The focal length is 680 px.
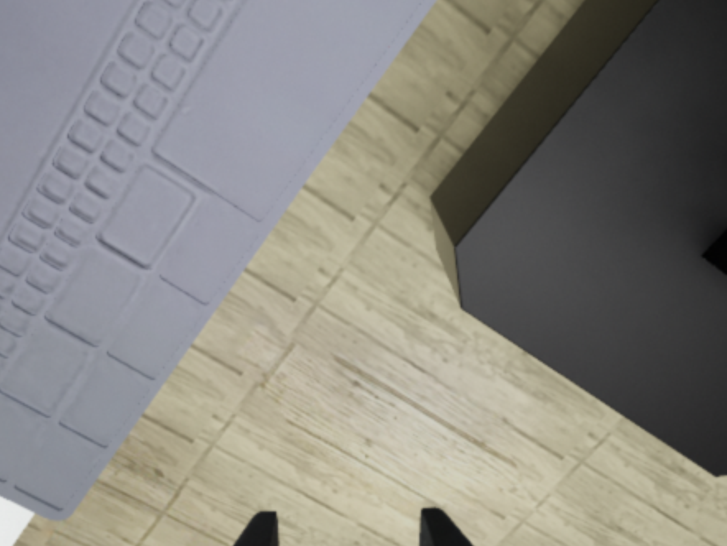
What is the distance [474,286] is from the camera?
86.9 cm

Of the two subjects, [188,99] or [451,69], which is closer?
[188,99]

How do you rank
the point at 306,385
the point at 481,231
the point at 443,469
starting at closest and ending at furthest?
the point at 481,231
the point at 306,385
the point at 443,469

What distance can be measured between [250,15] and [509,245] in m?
0.70

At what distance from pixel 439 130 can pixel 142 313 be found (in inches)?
34.44

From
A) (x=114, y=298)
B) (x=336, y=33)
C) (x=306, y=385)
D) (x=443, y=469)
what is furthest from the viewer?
(x=443, y=469)

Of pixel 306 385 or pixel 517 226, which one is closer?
pixel 517 226

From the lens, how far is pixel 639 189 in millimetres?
829

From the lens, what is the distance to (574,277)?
0.87 m

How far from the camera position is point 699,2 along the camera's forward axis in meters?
0.75

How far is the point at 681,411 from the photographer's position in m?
0.96

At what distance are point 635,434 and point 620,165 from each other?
2.190ft

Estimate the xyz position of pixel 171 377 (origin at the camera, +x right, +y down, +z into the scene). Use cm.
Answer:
(-33.5, 18.2, 118.2)

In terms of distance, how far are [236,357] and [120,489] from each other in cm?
36.5

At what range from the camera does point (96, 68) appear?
0.18 m

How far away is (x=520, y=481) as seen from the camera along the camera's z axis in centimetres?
131.5

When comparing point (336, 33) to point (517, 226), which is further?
point (517, 226)

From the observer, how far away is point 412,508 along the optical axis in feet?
4.36

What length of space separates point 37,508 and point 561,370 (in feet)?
2.59

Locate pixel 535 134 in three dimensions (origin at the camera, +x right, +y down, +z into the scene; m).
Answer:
(0.207, -0.168, 0.825)

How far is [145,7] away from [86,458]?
5.89 inches

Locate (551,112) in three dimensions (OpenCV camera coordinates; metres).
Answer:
(0.225, -0.192, 0.818)

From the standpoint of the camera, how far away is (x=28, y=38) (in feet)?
0.58
